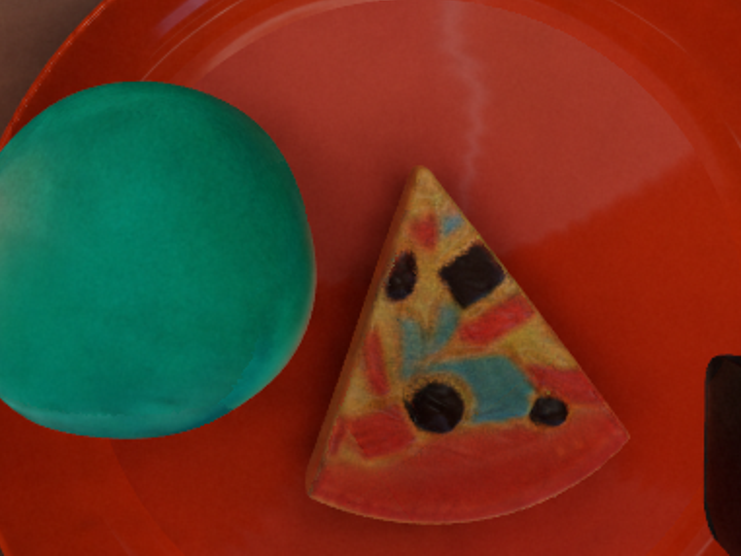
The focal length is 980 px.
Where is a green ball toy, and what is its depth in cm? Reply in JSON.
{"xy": [142, 271], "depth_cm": 15.0}
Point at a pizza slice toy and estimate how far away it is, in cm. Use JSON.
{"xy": [430, 372], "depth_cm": 19.0}
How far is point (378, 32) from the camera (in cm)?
20.7
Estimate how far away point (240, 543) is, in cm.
21.1
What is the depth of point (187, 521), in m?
0.211
